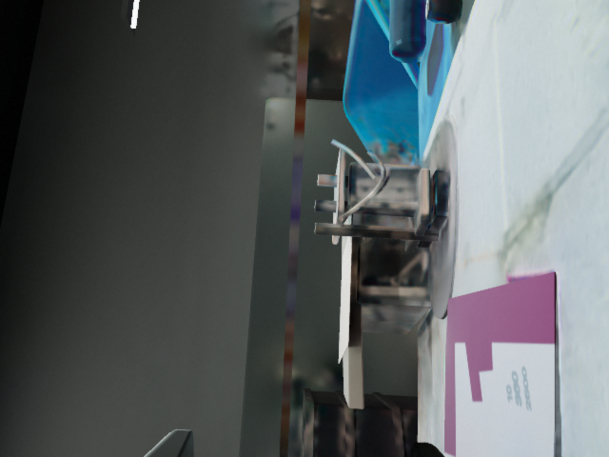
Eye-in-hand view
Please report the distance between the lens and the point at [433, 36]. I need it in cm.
136.0 centimeters
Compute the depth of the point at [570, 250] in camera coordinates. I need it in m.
0.557 meters
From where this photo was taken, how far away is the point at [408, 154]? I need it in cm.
184.1 centimeters
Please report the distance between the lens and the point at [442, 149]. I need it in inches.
43.9 inches
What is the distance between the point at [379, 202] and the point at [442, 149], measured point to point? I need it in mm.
134 millimeters
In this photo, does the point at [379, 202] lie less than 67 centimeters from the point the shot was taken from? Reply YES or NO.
NO
